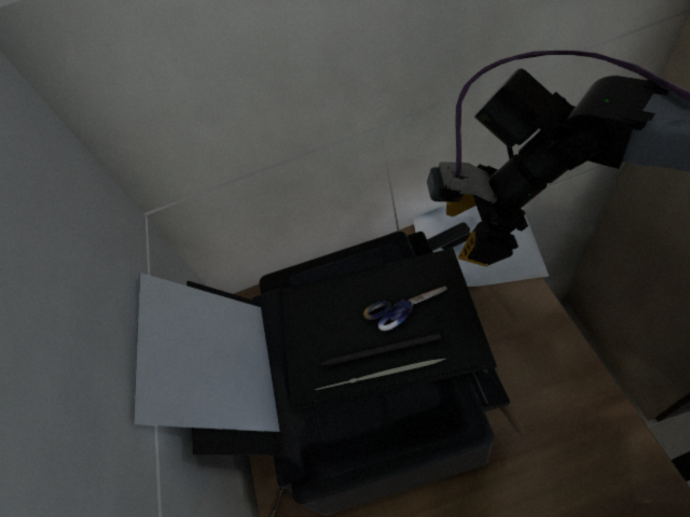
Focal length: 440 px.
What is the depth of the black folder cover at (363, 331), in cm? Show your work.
Actual span: about 29.8 cm
Edges: (285, 349), (475, 307)
Apparent span = sqrt((475 - 285)^2 + (349 - 307)^2) = 195 px
Distance = focal length * actual span / apparent span = 440 * 29.8 / 195 = 67.2 cm
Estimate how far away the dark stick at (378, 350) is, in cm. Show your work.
Actual span: about 18.4 cm
Edges: (319, 364), (440, 336)
Apparent span = sqrt((440 - 319)^2 + (364 - 336)^2) = 124 px
Distance = focal length * actual span / apparent span = 440 * 18.4 / 124 = 65.3 cm
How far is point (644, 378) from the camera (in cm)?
124.7
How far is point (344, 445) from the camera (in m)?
0.594
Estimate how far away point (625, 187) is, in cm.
105.4
